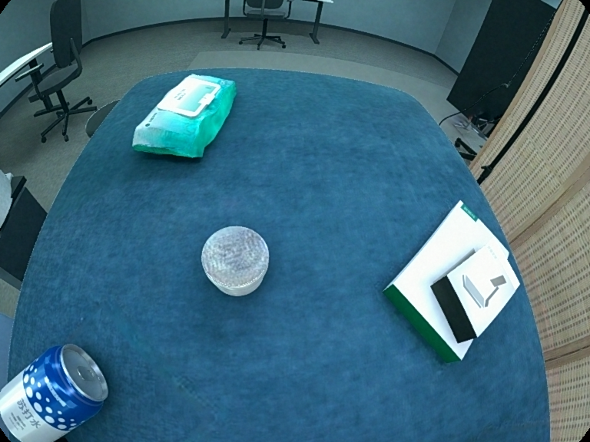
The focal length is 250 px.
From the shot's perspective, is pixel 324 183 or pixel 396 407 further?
pixel 324 183

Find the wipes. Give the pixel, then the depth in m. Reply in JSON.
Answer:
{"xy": [177, 123], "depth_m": 0.278}

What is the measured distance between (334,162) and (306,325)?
22.2 centimetres

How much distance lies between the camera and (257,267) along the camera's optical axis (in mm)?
194

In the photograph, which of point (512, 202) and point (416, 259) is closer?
point (416, 259)

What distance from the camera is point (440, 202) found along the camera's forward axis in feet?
1.062

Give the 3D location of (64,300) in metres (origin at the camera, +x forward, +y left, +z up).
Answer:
(0.173, 0.245, -0.084)

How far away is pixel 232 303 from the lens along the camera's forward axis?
0.211m

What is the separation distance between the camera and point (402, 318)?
0.221 metres

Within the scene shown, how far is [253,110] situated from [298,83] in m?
0.158

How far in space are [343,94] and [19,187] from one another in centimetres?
65.2

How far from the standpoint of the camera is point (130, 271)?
209 millimetres

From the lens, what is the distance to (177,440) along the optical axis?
13.1 centimetres

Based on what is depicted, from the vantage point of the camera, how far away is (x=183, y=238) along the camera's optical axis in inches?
9.44

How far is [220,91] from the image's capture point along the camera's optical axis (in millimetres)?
343

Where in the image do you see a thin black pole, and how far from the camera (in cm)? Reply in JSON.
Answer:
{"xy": [528, 116], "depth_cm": 45.2}

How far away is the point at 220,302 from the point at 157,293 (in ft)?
0.206

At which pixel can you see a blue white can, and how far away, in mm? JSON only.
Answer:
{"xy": [63, 371], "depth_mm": 97}

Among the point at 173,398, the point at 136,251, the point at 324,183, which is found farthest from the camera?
the point at 324,183

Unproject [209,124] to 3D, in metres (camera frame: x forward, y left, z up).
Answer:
(0.315, 0.119, 0.134)
